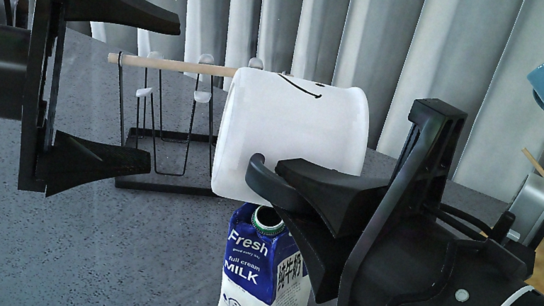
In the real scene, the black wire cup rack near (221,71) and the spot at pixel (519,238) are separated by 52 centimetres, point to point.
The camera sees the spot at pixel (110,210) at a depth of 76 centimetres.
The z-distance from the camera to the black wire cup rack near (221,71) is 75 centimetres.
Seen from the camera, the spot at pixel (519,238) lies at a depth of 30 centimetres.
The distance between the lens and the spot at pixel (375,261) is 26 centimetres.
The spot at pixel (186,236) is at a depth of 75 centimetres.
